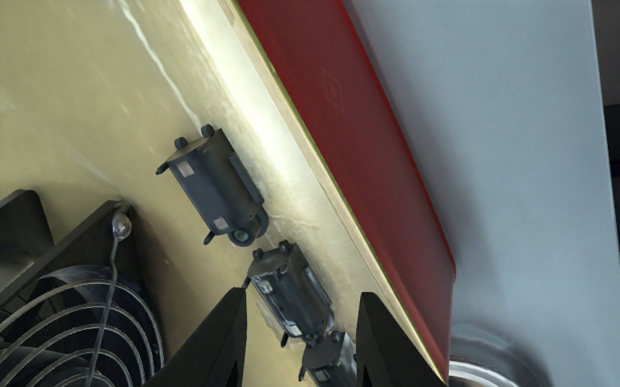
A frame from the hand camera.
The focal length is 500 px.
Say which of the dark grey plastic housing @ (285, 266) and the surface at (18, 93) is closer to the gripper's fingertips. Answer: the dark grey plastic housing @ (285, 266)
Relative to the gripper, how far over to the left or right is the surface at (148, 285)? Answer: 5.7 centimetres left
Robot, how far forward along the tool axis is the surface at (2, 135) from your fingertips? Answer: 6.5 centimetres
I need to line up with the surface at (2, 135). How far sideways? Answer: 9.8 centimetres left
